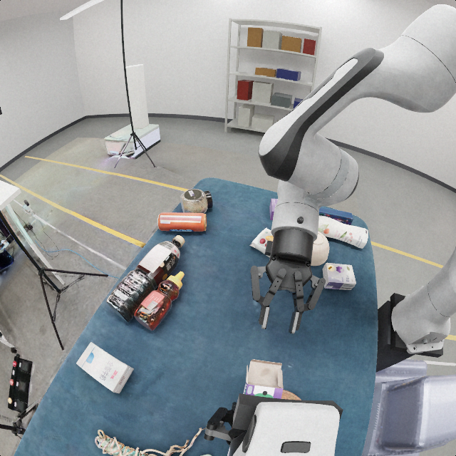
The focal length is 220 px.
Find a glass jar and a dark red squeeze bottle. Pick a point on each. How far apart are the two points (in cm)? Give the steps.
Glass jar: at (196, 200), depth ≈ 68.3 cm
Dark red squeeze bottle: at (153, 310), depth ≈ 43.2 cm
Gap in the image plane ≈ 26.8 cm
Depth gap = 68.3 − 43.2 = 25.1 cm
Distance = √(gap in the image plane² + depth gap²) = √(26.8² + 25.1²) = 36.7 cm
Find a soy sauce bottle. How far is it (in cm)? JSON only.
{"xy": [145, 271], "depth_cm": 49.0}
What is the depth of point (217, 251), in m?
0.627
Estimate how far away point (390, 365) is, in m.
0.485
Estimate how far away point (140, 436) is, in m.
0.272
